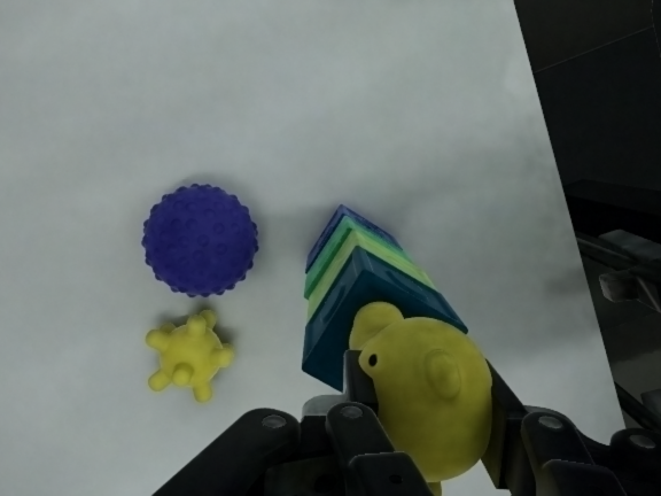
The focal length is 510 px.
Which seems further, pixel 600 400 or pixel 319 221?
pixel 600 400

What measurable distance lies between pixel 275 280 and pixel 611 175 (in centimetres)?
79.4

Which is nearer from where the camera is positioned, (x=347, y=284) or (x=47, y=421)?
(x=347, y=284)

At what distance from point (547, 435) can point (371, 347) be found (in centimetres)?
5.2

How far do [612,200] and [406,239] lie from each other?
511mm

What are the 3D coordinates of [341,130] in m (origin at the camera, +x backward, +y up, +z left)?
(-0.410, 0.095, -0.009)

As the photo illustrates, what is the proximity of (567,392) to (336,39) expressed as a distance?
0.363 m

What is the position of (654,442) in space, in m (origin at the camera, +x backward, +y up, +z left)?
(-0.115, -0.043, -0.072)

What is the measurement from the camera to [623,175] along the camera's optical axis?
3.159 ft

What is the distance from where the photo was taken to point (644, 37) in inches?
35.93

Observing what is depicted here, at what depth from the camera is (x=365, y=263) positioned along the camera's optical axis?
228 mm

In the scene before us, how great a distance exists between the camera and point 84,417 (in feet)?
1.511

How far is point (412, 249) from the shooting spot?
0.432m

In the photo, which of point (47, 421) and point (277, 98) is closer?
point (277, 98)

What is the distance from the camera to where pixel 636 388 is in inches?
50.04

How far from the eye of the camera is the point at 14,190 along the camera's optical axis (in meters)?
0.417

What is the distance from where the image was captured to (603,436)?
18.52 inches
